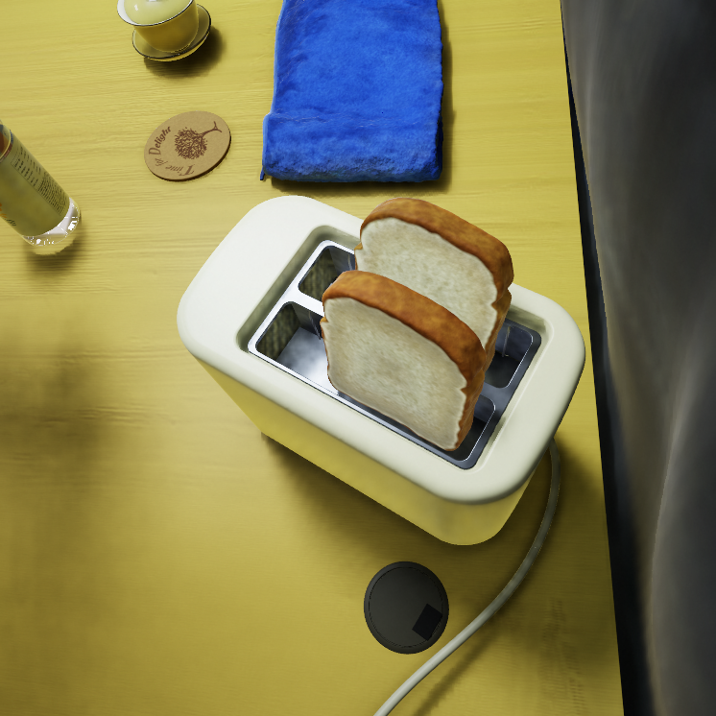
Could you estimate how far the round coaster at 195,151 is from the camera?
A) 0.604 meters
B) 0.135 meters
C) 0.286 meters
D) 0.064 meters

A)

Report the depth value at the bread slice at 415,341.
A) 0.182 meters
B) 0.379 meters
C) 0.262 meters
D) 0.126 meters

C)

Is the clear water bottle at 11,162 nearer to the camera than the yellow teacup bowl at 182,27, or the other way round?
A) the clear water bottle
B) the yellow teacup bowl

A)

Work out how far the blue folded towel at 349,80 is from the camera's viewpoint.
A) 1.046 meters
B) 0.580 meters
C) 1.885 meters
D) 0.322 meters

B)

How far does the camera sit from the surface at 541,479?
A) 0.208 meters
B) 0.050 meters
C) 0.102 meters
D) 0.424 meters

D)

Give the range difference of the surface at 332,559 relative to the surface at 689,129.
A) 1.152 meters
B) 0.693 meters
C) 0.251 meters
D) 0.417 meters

C)

